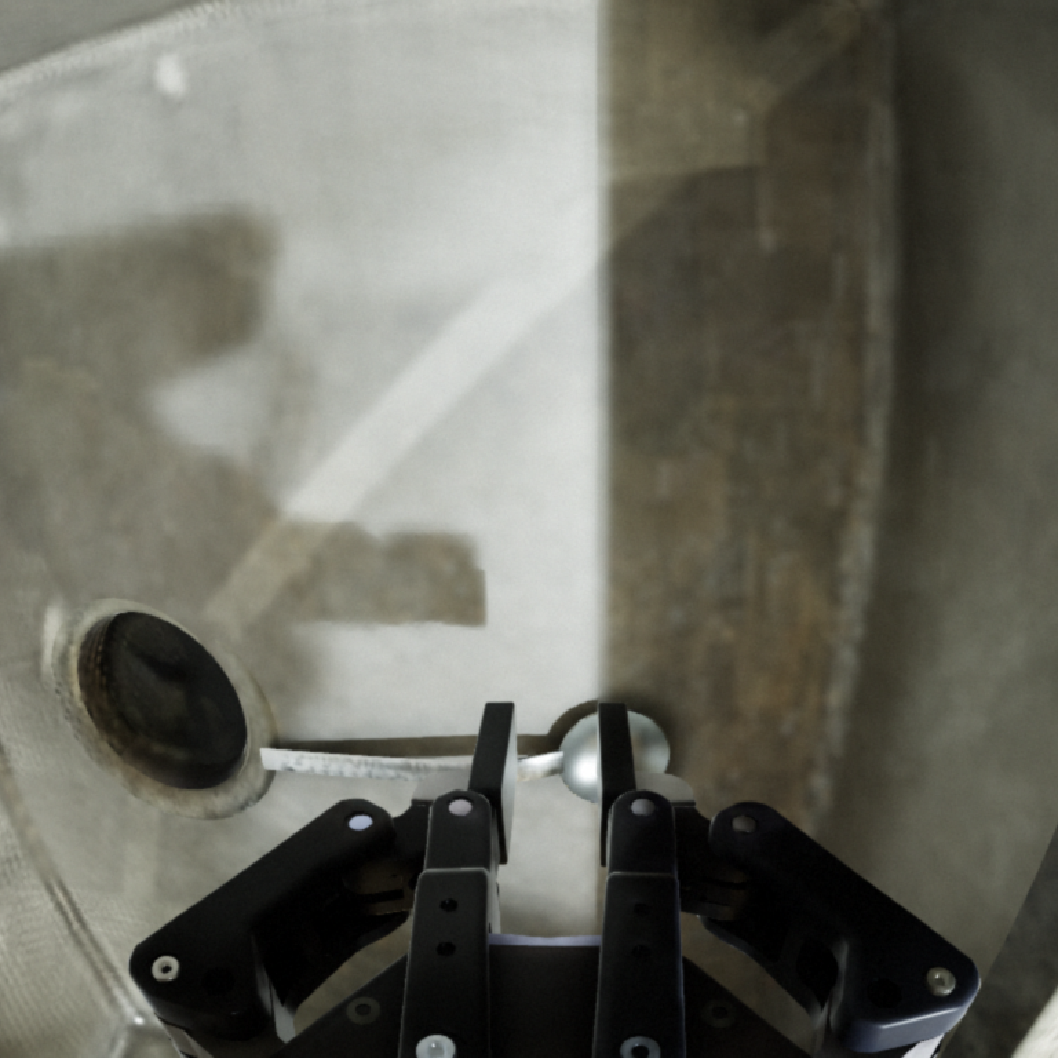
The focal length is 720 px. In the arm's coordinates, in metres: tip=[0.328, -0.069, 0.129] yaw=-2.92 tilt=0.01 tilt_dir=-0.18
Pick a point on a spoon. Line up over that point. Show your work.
Spoon: pixel (298, 759)
Going straight down, the gripper lands at: (562, 618)
Gap right in the image ≈ -0.103 m
Gap up in the image ≈ -0.060 m
Image right, in the arm's axes = (cos(yaw), sin(yaw)) = (cos(-2.92), sin(-2.92)) = (-0.976, -0.220)
Image up, in the arm's axes = (-sin(yaw), cos(yaw)) = (0.220, -0.976)
Move = gap right × image right + gap up × image up = -0.103 × (-0.976, -0.220) + (-0.060) × (0.220, -0.976) = (0.087, 0.081) m
New position = tip + move = (0.328, -0.069) + (0.087, 0.081) = (0.415, 0.012) m
Distance to move = √(0.087² + 0.081²) = 0.119 m
Lined up to begin with (within 0.02 m)? 0.119 ≥ 0.02, so no
